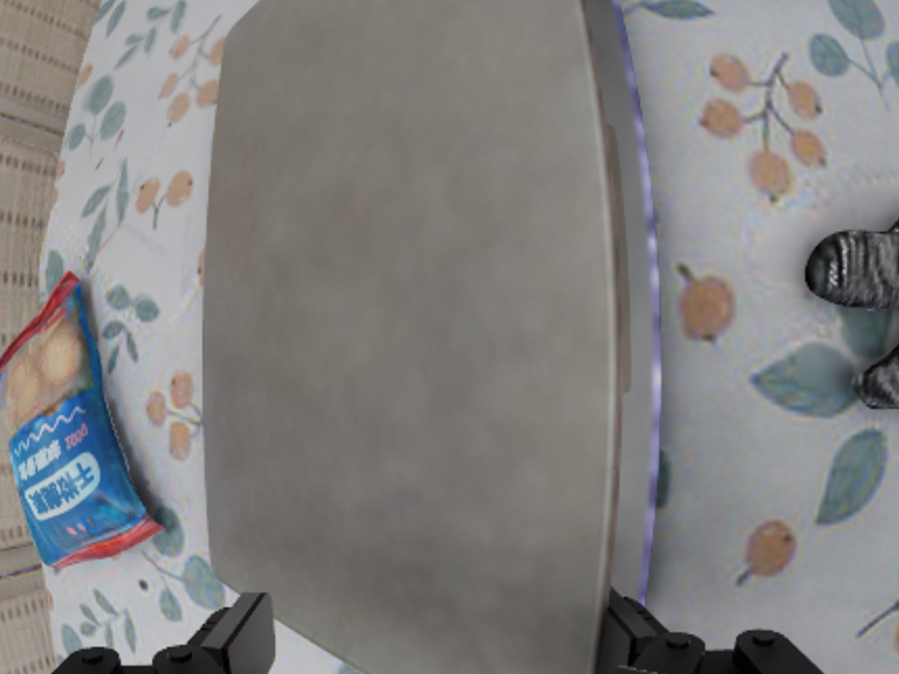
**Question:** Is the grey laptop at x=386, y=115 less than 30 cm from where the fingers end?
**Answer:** yes

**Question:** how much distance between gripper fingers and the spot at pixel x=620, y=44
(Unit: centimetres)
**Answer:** 23 cm

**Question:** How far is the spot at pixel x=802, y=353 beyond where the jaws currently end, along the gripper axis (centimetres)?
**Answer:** 3 cm

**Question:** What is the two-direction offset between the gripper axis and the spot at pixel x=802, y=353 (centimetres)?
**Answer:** 15 cm to the right / 8 cm up

